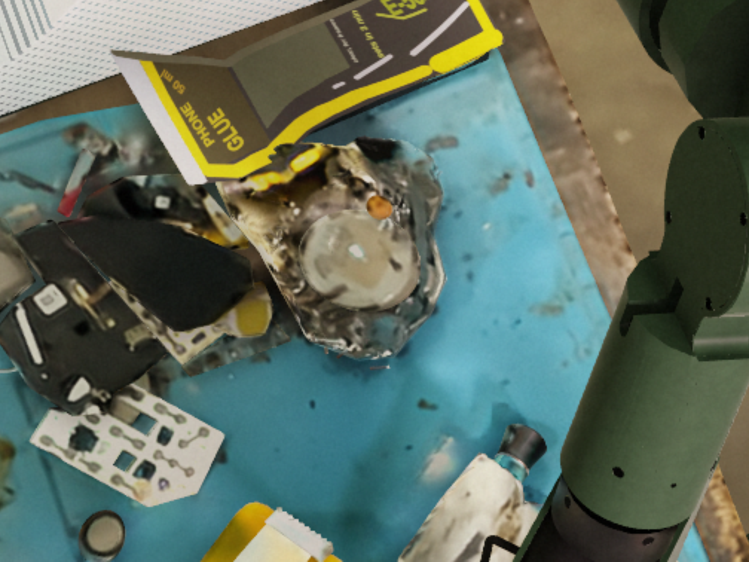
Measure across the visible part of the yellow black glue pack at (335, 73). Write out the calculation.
True span ≈ 12.9 cm
Opposite edges: (150, 120), (500, 33)
Span in the image = √((500 − 150)² + (120 − 33)²) = 361 px
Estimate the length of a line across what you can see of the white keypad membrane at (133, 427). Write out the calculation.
True span ≈ 3.6 cm
Opposite edges: (104, 483), (152, 394)
Span in the image = √((152 − 104)² + (483 − 394)²) = 101 px
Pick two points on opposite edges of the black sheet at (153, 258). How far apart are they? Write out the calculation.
True span ≈ 3.1 cm
Opposite edges: (126, 292), (180, 226)
Span in the image = √((180 − 126)² + (292 − 226)²) = 85 px
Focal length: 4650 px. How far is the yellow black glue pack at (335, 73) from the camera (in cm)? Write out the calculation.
Depth = focal length × true span / span in the image = 4650 × 12.9 / 361 = 166.2 cm
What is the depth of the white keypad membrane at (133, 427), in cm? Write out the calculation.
Depth = focal length × true span / span in the image = 4650 × 3.6 / 101 = 165.7 cm
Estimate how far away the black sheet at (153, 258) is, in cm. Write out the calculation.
Depth = focal length × true span / span in the image = 4650 × 3.1 / 85 = 169.6 cm
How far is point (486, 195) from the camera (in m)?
1.647
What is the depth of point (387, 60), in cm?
164.5
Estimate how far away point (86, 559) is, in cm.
159.2
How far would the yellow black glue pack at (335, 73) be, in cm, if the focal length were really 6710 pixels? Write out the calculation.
Depth = focal length × true span / span in the image = 6710 × 12.9 / 361 = 239.8 cm
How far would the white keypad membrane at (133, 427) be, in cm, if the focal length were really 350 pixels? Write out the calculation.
Depth = focal length × true span / span in the image = 350 × 3.6 / 101 = 12.5 cm
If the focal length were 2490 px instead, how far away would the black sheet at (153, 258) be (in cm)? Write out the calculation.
Depth = focal length × true span / span in the image = 2490 × 3.1 / 85 = 90.8 cm
